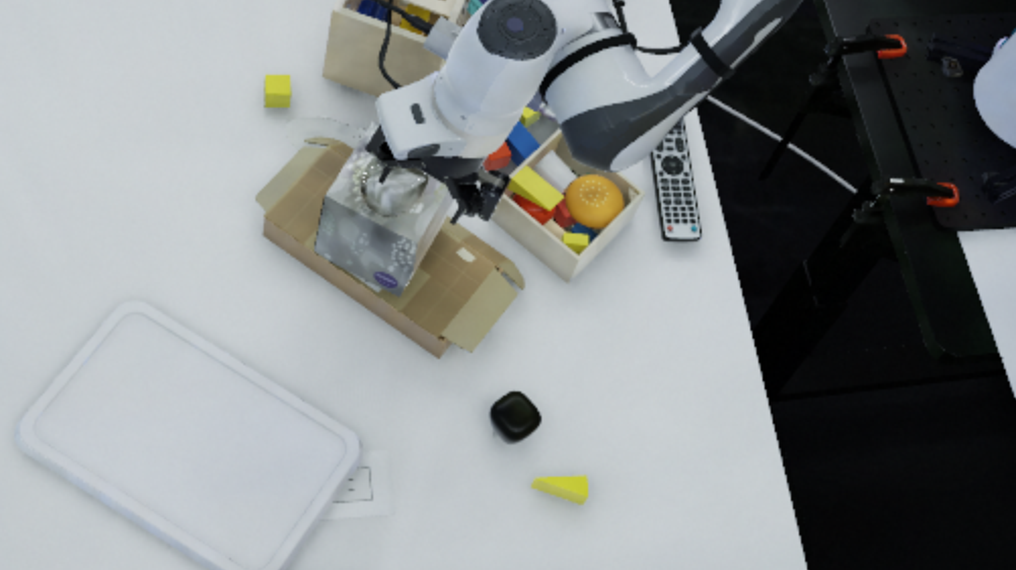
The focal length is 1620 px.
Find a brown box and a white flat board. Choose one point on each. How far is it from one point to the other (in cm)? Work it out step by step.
Brown box: pixel (467, 291), depth ~ 184.7 cm
White flat board: pixel (242, 479), depth ~ 171.1 cm
Difference in the image plane ~ 29.7 cm
Depth difference = 184.7 - 171.1 = 13.6 cm
Total distance = sqrt(difference in the image plane**2 + depth difference**2) = sqrt(29.7**2 + 13.6**2) = 32.7 cm
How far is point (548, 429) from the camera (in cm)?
183.8
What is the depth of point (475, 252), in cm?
187.4
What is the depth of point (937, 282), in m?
1.878
